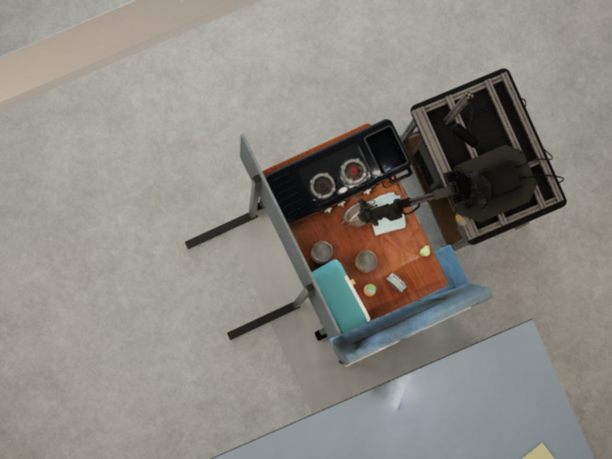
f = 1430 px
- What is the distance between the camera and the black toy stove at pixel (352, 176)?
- 459 cm
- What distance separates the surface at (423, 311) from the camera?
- 463 cm
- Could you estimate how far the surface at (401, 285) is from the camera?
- 455 cm
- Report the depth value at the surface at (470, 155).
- 467 cm
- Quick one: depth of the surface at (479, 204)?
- 448 cm
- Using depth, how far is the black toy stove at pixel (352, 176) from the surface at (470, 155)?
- 40 cm
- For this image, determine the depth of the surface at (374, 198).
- 463 cm
